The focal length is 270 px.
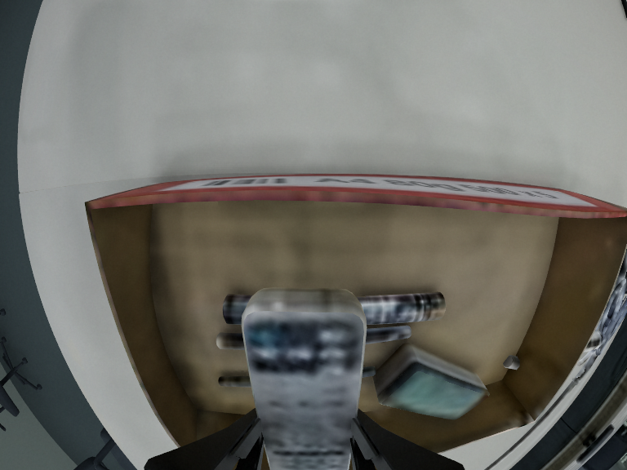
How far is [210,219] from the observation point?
0.163 meters

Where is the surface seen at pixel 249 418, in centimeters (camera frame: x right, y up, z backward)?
(-3.0, -8.5, -10.5)

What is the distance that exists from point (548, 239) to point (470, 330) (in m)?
0.106

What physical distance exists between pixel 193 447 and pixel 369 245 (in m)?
0.145

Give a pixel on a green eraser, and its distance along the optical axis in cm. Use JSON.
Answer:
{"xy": [408, 384], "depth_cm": 16.8}

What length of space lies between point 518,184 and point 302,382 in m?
0.194

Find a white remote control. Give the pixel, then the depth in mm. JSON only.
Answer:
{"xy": [314, 392], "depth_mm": 101}

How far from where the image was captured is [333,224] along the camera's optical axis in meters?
0.166

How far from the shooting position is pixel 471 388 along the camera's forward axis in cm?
17.7

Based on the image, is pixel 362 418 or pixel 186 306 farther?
pixel 186 306

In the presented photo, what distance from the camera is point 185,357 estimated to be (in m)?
0.198

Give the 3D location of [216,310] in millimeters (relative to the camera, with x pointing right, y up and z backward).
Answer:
(-70, -54, -183)

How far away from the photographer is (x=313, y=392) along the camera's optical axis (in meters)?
0.101

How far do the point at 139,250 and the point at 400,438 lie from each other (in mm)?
169

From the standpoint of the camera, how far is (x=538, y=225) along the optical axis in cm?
16.9

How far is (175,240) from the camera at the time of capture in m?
0.167

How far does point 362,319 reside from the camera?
94 mm

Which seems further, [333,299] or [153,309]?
[153,309]

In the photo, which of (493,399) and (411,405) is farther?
(493,399)
